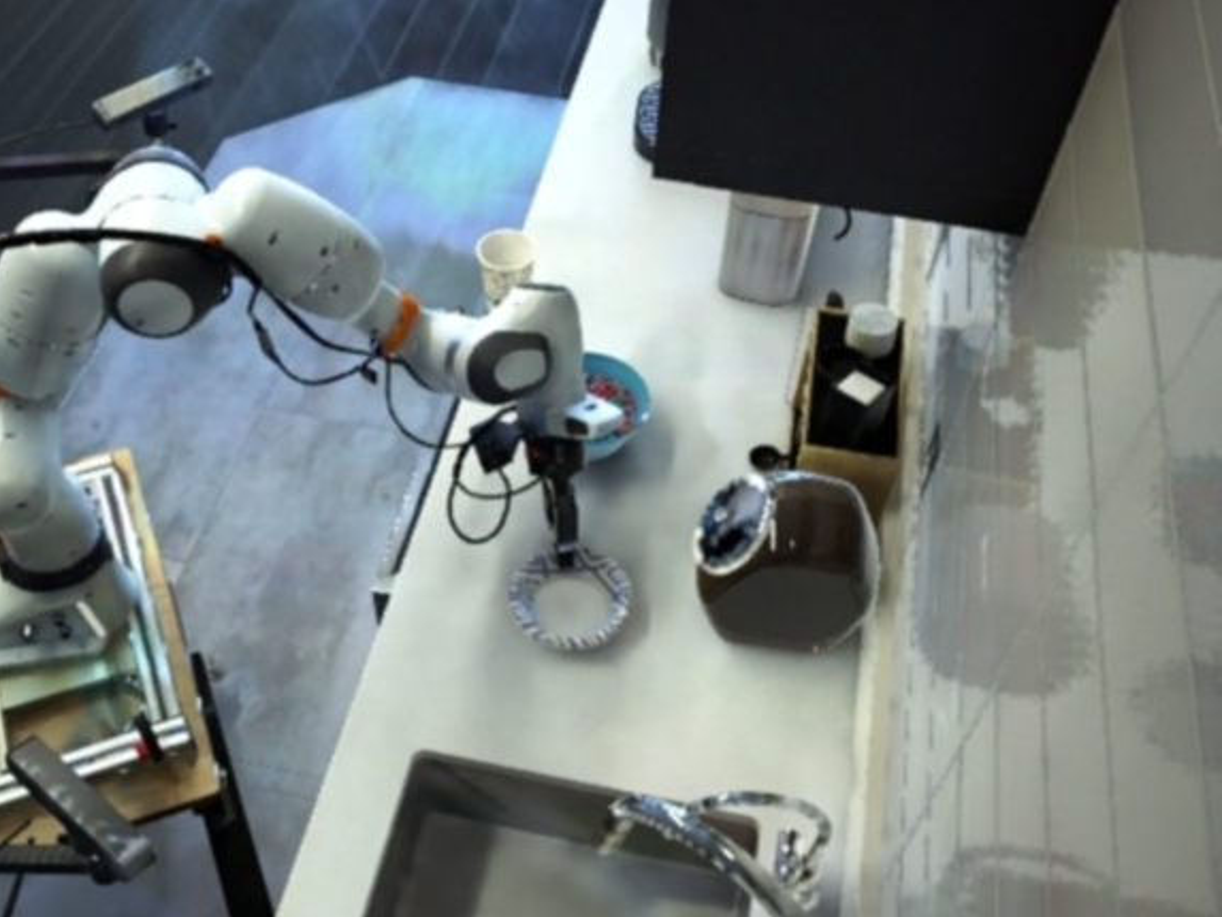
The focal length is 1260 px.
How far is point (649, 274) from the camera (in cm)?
197.9
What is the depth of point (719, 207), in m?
2.08
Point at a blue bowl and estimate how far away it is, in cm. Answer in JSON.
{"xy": [593, 451], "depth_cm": 169.5}
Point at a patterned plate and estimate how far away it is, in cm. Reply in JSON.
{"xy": [555, 617], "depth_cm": 157.7}
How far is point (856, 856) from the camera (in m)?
1.31
